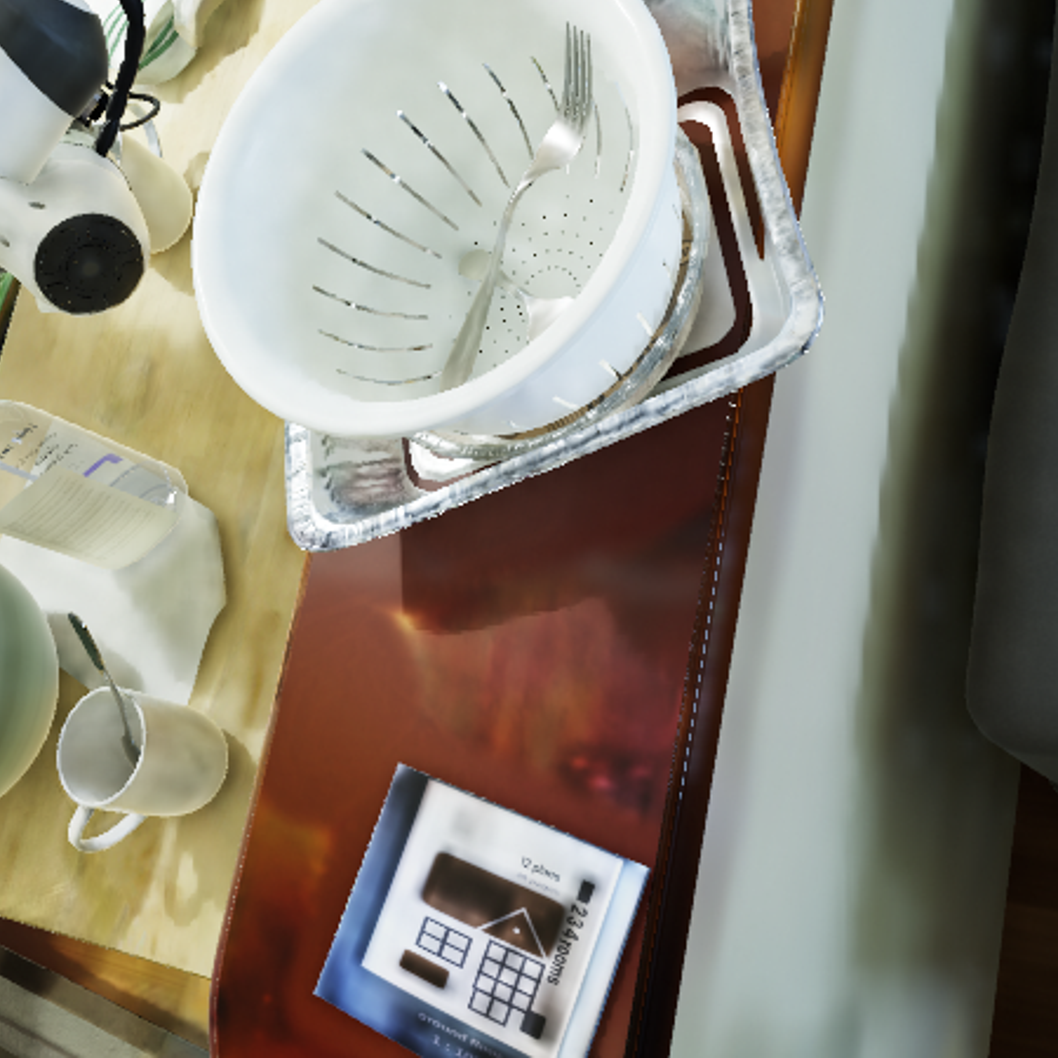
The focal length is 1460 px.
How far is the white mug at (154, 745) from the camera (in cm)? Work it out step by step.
Physical span ≈ 11.2 cm
Edges: (63, 785), (213, 720)
Apparent span = √((213 − 63)² + (785 − 720)²) = 163 px
Distance = focal length × physical span / apparent span = 1460 × 11.2 / 163 = 100.3 cm
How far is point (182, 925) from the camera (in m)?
1.049
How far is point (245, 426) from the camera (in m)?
1.158
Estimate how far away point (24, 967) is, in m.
2.327
